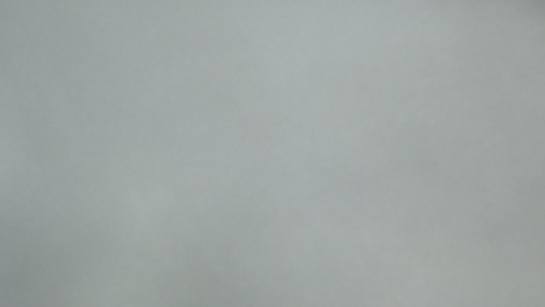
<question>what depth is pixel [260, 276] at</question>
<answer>23.1 cm</answer>
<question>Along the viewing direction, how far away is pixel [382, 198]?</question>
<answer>22.8 cm</answer>
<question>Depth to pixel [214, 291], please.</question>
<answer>23.2 cm</answer>
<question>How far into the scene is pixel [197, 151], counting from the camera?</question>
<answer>23.5 cm</answer>
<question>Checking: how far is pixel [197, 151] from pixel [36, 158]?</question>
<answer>7.9 cm</answer>
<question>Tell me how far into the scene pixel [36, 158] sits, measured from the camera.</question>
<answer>23.9 cm</answer>
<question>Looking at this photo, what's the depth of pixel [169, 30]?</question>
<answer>23.7 cm</answer>
